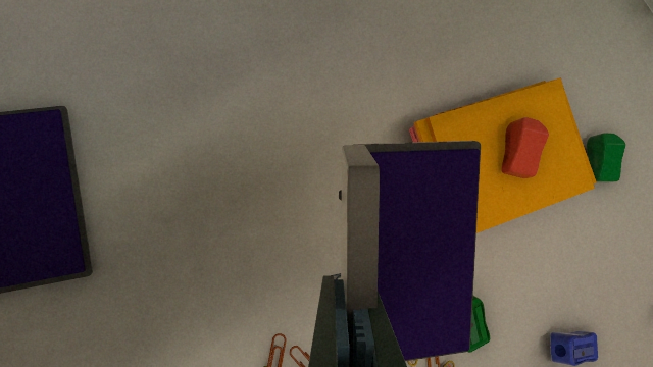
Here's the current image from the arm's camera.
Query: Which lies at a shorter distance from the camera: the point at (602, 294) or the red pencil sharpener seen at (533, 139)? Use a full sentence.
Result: Between the red pencil sharpener seen at (533, 139) and the point at (602, 294), the nearer to the camera turns out to be the red pencil sharpener seen at (533, 139).
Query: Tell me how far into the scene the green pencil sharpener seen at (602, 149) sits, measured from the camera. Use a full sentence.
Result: Seen from the camera, the green pencil sharpener seen at (602, 149) lies at a depth of 372 mm.
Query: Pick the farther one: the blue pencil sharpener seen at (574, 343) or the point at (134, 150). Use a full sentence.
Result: Seen from the camera, of the blue pencil sharpener seen at (574, 343) and the point at (134, 150) the further one is the blue pencil sharpener seen at (574, 343).
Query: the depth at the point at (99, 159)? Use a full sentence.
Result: From the viewpoint of this photo, the point at (99, 159) is 293 mm away.
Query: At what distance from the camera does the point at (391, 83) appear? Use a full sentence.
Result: From the viewpoint of this photo, the point at (391, 83) is 349 mm away.
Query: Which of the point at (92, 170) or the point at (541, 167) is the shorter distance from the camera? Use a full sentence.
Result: Of the point at (92, 170) and the point at (541, 167), nearest the camera position is the point at (92, 170).
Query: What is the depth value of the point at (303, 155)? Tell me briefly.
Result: The point at (303, 155) is at a depth of 327 mm.
